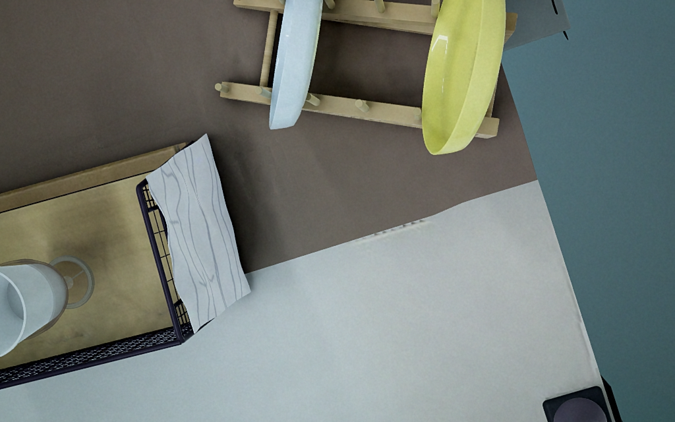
If you measured from the camera, would point (509, 414) or the yellow plate seen at (455, 117) be closer?
1: the yellow plate seen at (455, 117) 2: point (509, 414)
1
If you measured from the camera, would point (279, 316) or the wooden shelf seen at (144, 266) be closer?
1: point (279, 316) 2: the wooden shelf seen at (144, 266)
2
If you measured from the camera, would the light blue plate seen at (300, 59) or point (418, 324) be closer?
1: point (418, 324) 2: the light blue plate seen at (300, 59)
2
If you measured from the camera, would the stemmed glass seen at (70, 271) or point (364, 349) be closer?
1: the stemmed glass seen at (70, 271) 2: point (364, 349)
1
Need depth of point (221, 62) from the camera.
1: 0.937 m 2: 0.500 m 3: 0.267 m 4: 0.143 m
1
